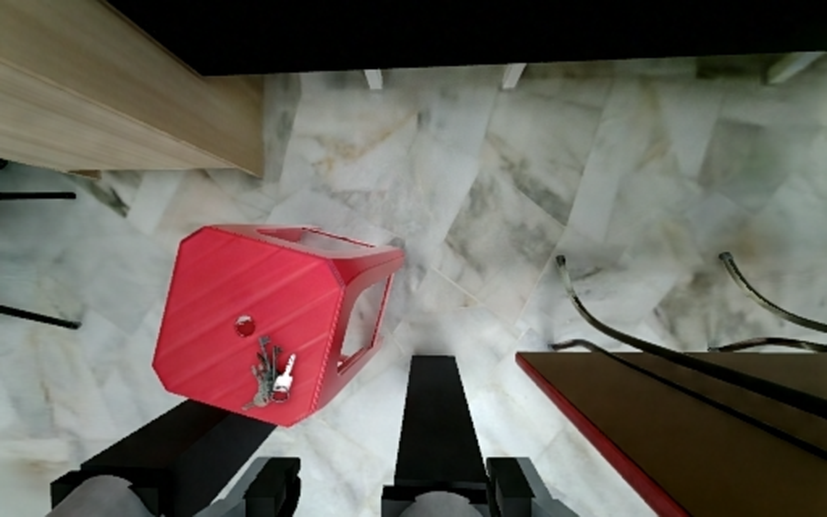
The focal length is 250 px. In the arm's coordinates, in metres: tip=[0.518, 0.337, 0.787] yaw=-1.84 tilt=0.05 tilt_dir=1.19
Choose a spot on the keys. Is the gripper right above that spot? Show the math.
Keys: pixel (273, 375)
Going straight down, the gripper lands at: (423, 277)
Error right in the image ≈ -0.215 m
Error up in the image ≈ -0.102 m
Image right, in the arm's axes = (cos(yaw), sin(yaw)) = (cos(-1.84), sin(-1.84)) = (-0.266, -0.964)
Image up, in the arm's axes = (-sin(yaw), cos(yaw)) = (0.964, -0.266)
Move = error right * image right + error up * image up = -0.215 * (-0.266, -0.964) + (-0.102) * (0.964, -0.266) = (-0.041, 0.234) m
Goal = tip + move = (0.518, 0.337) + (-0.041, 0.234) = (0.477, 0.571) m
Length of the move = sqrt((-0.041)^2 + 0.234^2) = 0.238 m
Lined up (within 0.02 m)? 0.238 >= 0.02, so no
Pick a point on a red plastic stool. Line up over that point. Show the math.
Red plastic stool: pixel (212, 278)
Going straight down, the gripper lands at: (423, 277)
Error right in the image ≈ -0.321 m
Error up in the image ≈ 0.040 m
Image right, in the arm's axes = (cos(yaw), sin(yaw)) = (cos(-1.84), sin(-1.84)) = (-0.266, -0.964)
Image up, in the arm's axes = (-sin(yaw), cos(yaw)) = (0.964, -0.266)
Move = error right * image right + error up * image up = -0.321 * (-0.266, -0.964) + 0.040 * (0.964, -0.266) = (0.124, 0.299) m
Goal = tip + move = (0.518, 0.337) + (0.124, 0.299) = (0.642, 0.636) m
Length of the move = sqrt(0.124^2 + 0.299^2) = 0.324 m
Lined up to begin with (within 0.02 m)? 0.324 >= 0.02, so no
